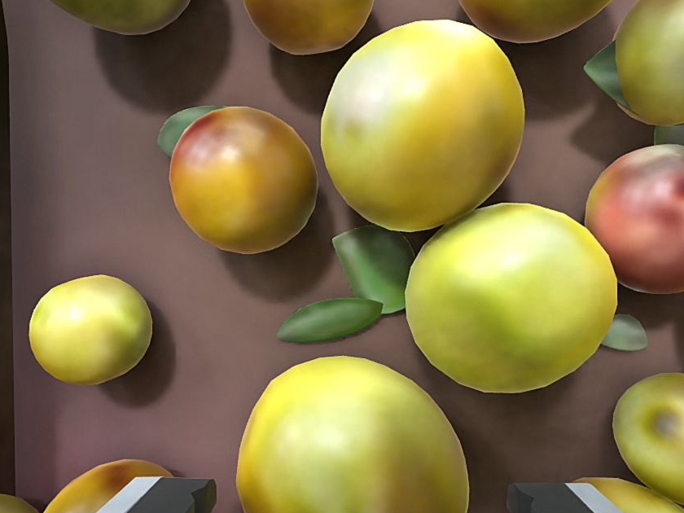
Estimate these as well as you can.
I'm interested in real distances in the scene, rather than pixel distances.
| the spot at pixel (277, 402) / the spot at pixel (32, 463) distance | 10 centimeters |
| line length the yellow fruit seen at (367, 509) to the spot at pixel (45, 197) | 12 centimeters |
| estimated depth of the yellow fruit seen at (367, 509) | 7 centimeters |
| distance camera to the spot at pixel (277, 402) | 8 centimeters |
